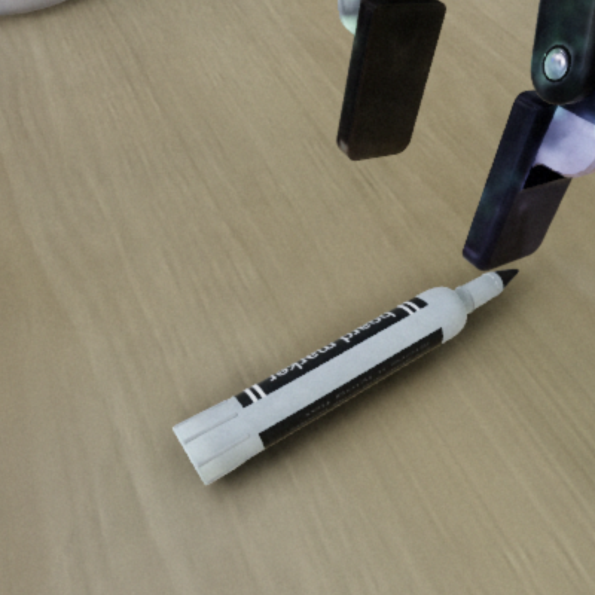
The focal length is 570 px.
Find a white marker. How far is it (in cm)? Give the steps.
Location: (438, 310)
Endpoints: (339, 338), (367, 387)
Span in pixels = √((367 − 339)² + (387 − 338)²) = 56 px
Physical span ≈ 1.7 cm
Distance from the camera = focal length × physical span / span in pixels = 570 × 1.7 / 56 = 17.3 cm
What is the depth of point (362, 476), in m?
0.160
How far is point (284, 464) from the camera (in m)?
0.162
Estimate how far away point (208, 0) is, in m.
0.331
